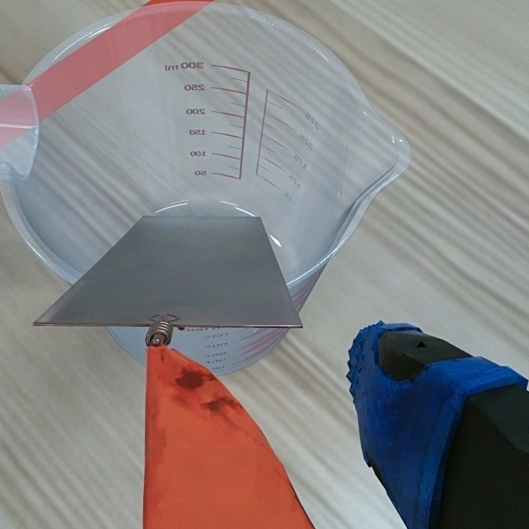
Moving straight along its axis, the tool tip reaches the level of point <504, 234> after 0.132 meters.
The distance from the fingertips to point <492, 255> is 0.175 meters.
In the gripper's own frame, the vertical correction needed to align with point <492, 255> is 0.058 meters down.
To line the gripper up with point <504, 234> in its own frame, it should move 0.115 meters right and 0.054 meters down.
